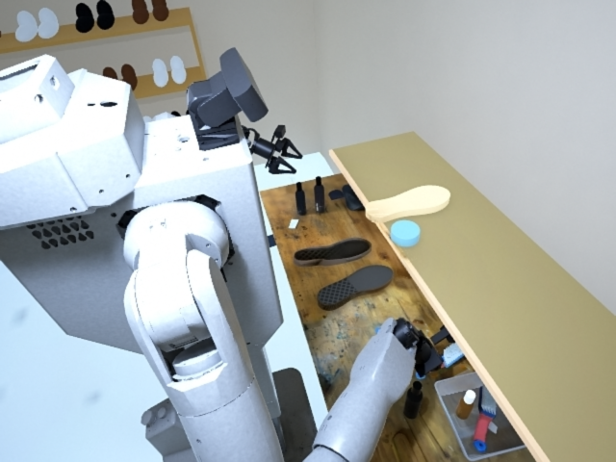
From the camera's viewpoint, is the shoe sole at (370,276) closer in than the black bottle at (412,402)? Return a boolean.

false

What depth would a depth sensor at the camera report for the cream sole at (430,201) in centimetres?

Close to 113.9 cm.

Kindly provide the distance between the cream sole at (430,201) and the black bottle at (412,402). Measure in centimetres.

My estimate is 54.6 cm.

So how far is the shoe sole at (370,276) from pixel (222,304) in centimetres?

That's roughly 84.6 cm.

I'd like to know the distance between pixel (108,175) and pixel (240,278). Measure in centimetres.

They're about 29.7 cm apart.

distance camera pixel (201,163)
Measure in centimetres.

Estimated at 56.0 cm.

